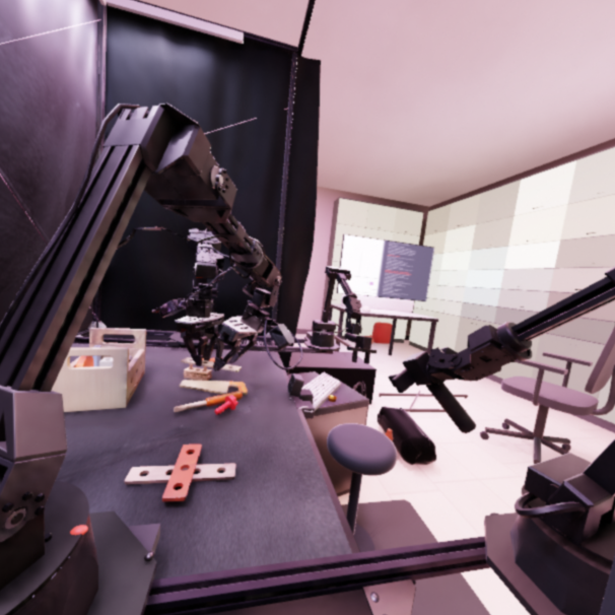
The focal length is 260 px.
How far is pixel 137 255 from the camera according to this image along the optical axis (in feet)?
3.605

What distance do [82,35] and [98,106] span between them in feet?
0.662

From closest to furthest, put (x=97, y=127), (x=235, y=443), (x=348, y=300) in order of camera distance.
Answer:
1. (x=235, y=443)
2. (x=348, y=300)
3. (x=97, y=127)

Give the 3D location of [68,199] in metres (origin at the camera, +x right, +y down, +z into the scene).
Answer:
(-0.822, -0.370, 0.884)

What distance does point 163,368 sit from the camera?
30.66 inches

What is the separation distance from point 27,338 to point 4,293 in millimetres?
782

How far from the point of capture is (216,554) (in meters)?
0.282

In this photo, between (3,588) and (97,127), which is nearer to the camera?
(3,588)

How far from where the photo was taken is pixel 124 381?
0.536m

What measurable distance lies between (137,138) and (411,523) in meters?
1.653

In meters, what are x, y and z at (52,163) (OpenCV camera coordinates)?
(-0.795, -0.445, 0.800)

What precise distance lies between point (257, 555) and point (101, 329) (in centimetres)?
64.9

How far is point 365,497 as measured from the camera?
134.7 cm

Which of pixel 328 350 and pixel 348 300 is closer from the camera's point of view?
pixel 348 300

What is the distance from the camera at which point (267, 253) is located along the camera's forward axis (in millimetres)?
1225

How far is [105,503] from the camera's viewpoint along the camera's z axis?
32.4 cm

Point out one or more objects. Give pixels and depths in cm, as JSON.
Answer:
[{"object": "screwdriver", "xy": [218, 399], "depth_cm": 59.7}, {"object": "light wooden strip", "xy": [154, 472], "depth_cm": 37.6}, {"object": "wooden toolbox", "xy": [121, 377], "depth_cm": 53.3}, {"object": "black bag", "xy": [420, 447], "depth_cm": 160.9}, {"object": "orange strip", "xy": [188, 460], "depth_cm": 40.0}]

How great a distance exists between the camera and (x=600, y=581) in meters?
0.234
